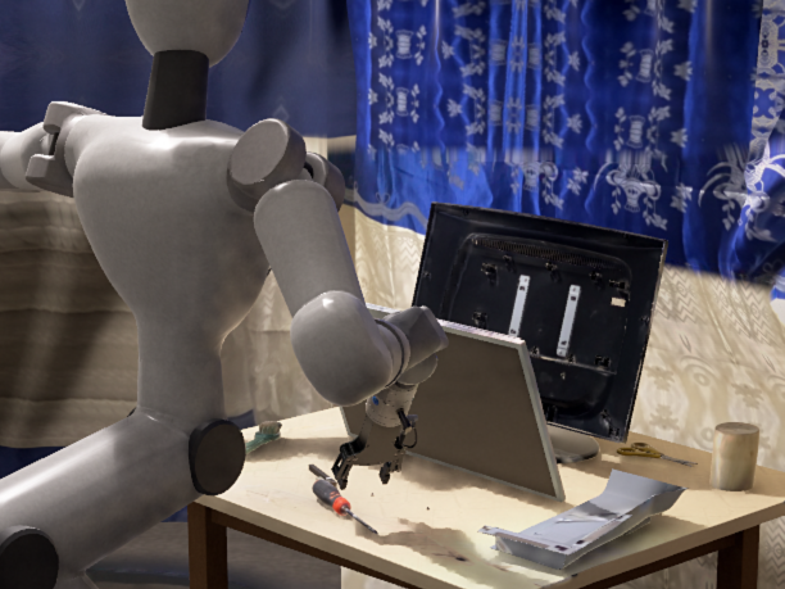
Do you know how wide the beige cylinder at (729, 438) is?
6 centimetres.
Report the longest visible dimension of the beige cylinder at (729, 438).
10 centimetres.
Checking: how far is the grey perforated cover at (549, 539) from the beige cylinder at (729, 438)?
37 centimetres.
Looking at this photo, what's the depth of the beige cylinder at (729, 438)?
287 centimetres.
